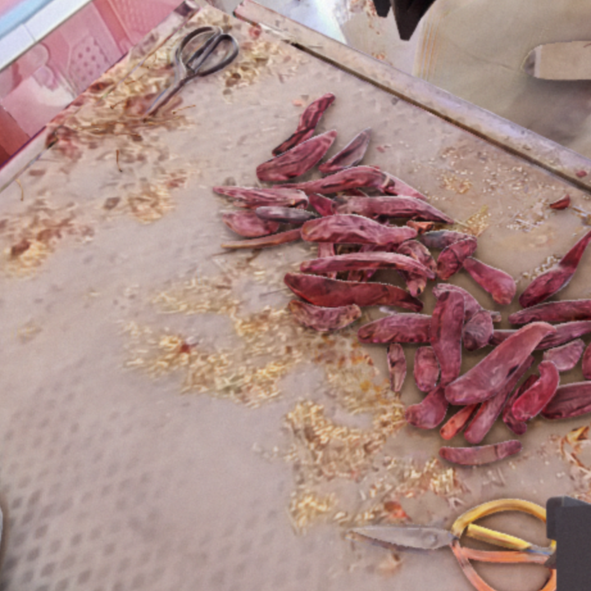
<question>Of the two, the dark red vegetable located at (466, 249) and the spot at (573, 567), which one is farther back?</question>
<answer>the dark red vegetable located at (466, 249)</answer>
<question>Find the distance between the big chili located at (530, 336) and the camera. In inches, please. No need to be exact.</question>
<answer>about 26 inches</answer>
<question>Distance, the spot at (573, 567) to the big chili located at (530, 336)? In inches, please. No need to be exact.</question>
<answer>about 18 inches</answer>
<question>Find the distance between the spot at (223, 214) and the dark red vegetable located at (466, 249). In inches, please. No need to be exact.</question>
<answer>about 13 inches</answer>
<question>Compared with the spot at (539, 130), is the spot at (223, 214) farther from the camera?</question>
<answer>no</answer>
<question>is the spot at (564, 177) more distant from the lens than the spot at (267, 9)</question>
<answer>no</answer>
<question>Depth of the spot at (495, 26) from the viewer? In inches, please. No need to be exact.</question>
<answer>about 38 inches</answer>
<question>what is distance of the spot at (471, 439) to the camera
In inches, please. No need to be exact.</question>
<answer>about 25 inches</answer>
